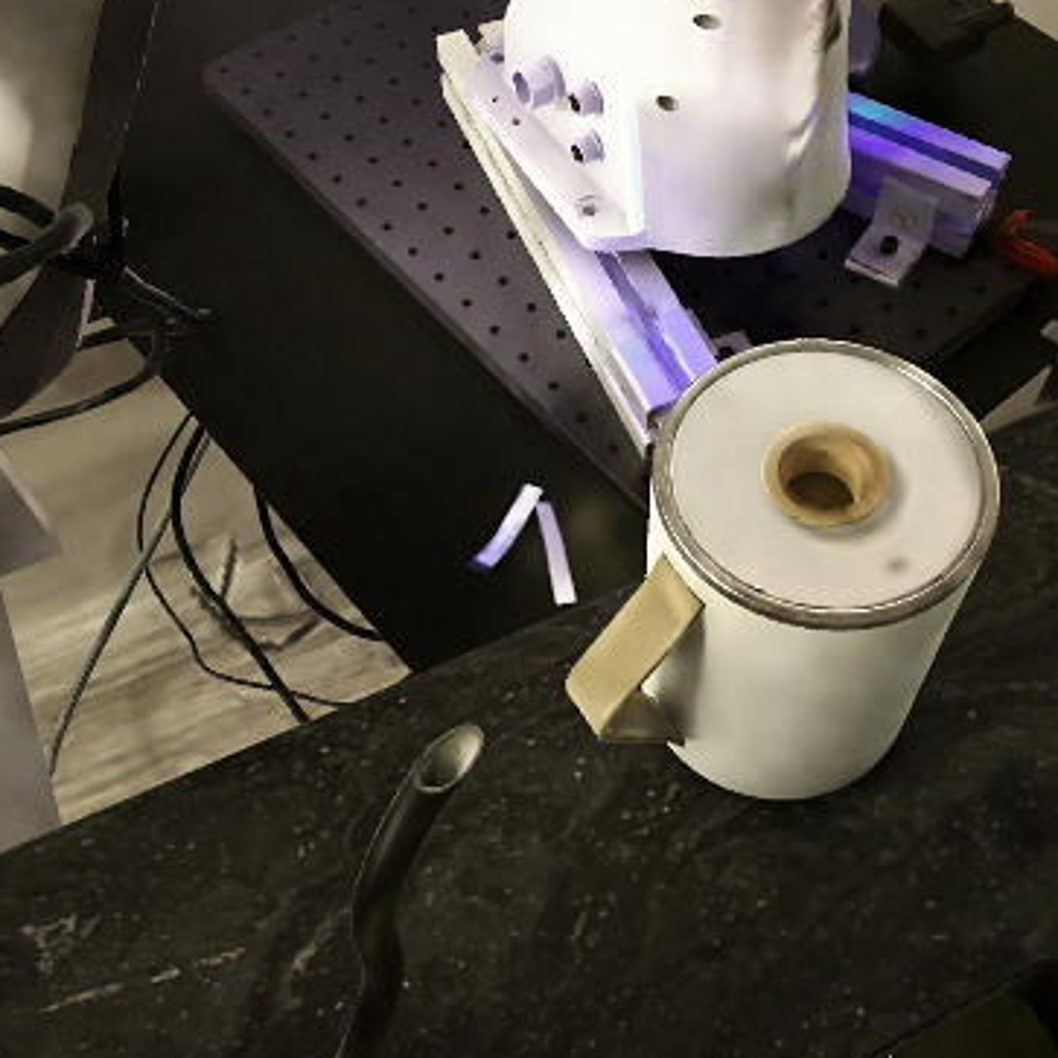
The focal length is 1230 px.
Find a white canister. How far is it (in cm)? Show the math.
Position in the image: (750, 703)
Edges: (650, 509), (949, 626)
Span in the image = sqrt((949 - 650)^2 + (626 - 509)^2) = 321 px
Real span ≈ 8.6 cm
Distance = focal length * real span / span in the image = 1230 * 8.6 / 321 = 33.0 cm
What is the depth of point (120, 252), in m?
0.329
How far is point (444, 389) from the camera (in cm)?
66.1
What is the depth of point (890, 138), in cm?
69.7
